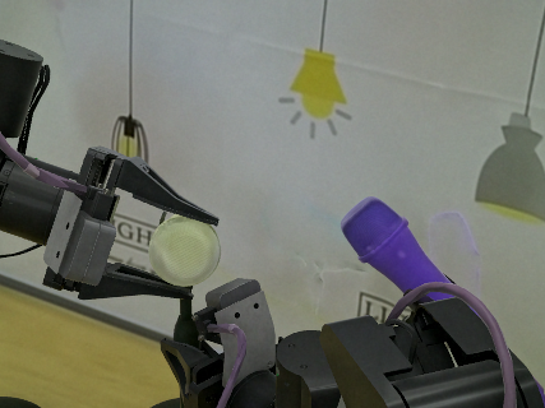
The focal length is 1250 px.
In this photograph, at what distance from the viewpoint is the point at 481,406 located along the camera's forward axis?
70.1cm

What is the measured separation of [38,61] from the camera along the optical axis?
0.873m

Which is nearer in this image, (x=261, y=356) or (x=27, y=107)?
(x=27, y=107)

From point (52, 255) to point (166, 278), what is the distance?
8.7cm

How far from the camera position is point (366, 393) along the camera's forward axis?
28.35 inches

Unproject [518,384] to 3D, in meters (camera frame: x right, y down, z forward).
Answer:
(0.140, 0.103, 0.713)

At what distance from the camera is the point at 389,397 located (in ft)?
2.289

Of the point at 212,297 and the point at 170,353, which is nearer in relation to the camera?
the point at 212,297

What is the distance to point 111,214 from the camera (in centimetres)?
91.5

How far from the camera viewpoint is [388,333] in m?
0.771

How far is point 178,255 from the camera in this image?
0.866m

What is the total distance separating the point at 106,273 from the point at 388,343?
22.9cm

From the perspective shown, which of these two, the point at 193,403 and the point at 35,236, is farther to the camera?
the point at 193,403

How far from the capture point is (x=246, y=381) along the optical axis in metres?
1.033

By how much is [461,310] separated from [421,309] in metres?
0.029

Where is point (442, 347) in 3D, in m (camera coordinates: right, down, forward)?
(0.108, 0.091, 0.797)

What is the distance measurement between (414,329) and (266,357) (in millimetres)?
296

